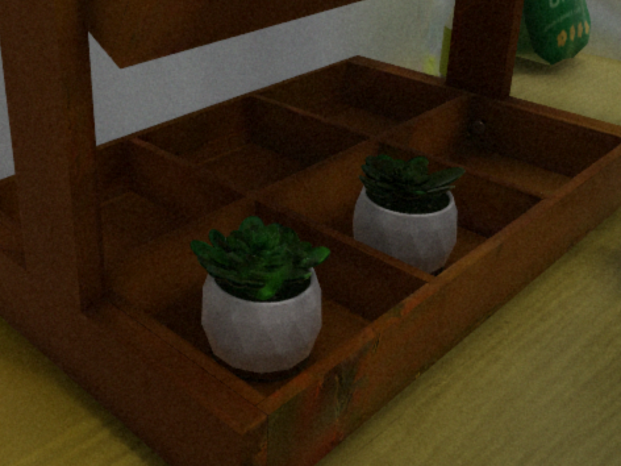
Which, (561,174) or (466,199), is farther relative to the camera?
(561,174)

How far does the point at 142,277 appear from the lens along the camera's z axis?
417 millimetres

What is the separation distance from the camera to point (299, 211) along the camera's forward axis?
1.671 ft

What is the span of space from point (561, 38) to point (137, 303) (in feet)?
1.875

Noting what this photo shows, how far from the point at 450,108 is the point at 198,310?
0.933 feet

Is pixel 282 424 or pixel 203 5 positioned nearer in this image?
pixel 203 5

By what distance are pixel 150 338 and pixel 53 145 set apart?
0.317ft

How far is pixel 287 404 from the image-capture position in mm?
326

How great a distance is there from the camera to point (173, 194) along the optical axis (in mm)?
522

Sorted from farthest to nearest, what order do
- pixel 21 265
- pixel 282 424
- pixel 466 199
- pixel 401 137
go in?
pixel 401 137
pixel 466 199
pixel 21 265
pixel 282 424

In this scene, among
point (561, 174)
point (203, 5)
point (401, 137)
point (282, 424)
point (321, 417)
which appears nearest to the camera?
point (203, 5)

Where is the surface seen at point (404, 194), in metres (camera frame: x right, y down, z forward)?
(0.051, -0.022, 0.446)

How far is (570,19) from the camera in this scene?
80.2cm

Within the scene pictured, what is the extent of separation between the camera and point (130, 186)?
553 mm

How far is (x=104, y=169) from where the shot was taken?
0.528m

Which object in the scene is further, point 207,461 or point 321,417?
point 321,417

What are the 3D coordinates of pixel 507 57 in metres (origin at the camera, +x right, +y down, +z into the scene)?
(0.151, -0.136, 0.617)

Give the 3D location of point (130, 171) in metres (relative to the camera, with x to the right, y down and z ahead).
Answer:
(-0.128, -0.043, 0.546)

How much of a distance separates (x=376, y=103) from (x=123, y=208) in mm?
273

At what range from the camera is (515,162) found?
63.3 cm

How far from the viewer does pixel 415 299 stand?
15.46 inches

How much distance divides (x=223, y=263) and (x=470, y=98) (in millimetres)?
333

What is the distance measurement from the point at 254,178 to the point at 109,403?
0.248 meters
